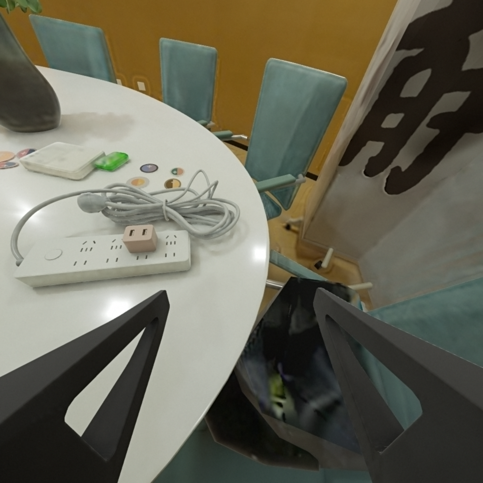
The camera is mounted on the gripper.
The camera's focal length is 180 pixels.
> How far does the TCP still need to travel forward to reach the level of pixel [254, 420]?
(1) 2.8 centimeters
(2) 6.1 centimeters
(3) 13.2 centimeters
(2)
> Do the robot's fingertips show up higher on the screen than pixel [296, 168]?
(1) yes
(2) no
(2)
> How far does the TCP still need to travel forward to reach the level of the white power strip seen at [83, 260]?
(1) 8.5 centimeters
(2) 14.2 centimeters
(2)
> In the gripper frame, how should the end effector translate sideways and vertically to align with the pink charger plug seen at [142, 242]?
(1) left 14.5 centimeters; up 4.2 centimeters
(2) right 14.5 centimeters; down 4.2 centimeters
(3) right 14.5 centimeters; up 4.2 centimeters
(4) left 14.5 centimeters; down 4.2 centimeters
(4)
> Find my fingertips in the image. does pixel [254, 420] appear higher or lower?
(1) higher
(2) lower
(2)
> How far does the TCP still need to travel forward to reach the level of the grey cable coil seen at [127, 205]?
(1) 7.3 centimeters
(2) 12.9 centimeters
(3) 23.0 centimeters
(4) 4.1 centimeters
(3)
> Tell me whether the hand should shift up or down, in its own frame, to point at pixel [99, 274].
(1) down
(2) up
(1)
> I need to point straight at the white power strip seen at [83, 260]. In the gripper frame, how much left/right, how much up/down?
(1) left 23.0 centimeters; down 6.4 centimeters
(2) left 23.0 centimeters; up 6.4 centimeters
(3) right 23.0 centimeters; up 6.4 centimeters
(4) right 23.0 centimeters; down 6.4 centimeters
(1)
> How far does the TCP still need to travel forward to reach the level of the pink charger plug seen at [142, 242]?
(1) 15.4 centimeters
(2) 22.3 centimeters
(1)
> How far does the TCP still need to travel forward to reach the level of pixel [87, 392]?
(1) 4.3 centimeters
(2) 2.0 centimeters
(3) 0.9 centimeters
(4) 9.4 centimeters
(2)
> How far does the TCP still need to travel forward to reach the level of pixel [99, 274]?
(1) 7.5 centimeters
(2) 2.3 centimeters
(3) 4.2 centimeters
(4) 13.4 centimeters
(4)
